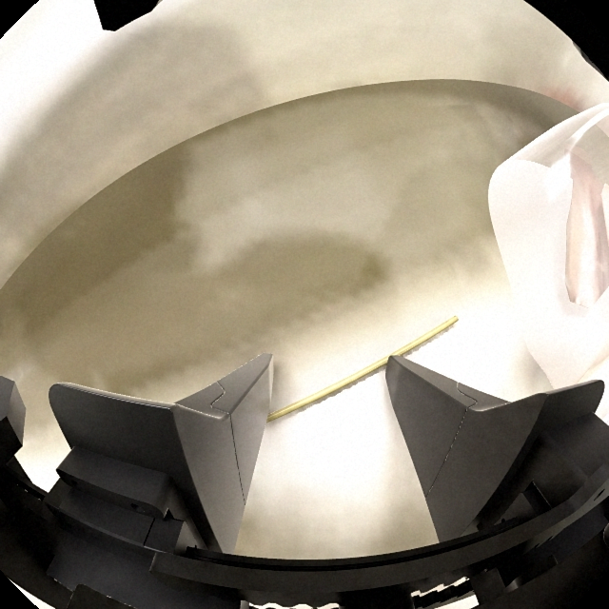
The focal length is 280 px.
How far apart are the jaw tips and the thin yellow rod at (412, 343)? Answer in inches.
1.4 in

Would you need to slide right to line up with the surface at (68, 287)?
no

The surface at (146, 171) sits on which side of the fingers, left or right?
left

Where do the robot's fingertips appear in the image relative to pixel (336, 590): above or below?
above

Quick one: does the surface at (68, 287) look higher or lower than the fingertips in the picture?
higher

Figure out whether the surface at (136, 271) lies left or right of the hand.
left

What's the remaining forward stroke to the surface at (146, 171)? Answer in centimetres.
4.9 cm

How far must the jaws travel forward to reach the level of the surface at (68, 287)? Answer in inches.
0.7 in

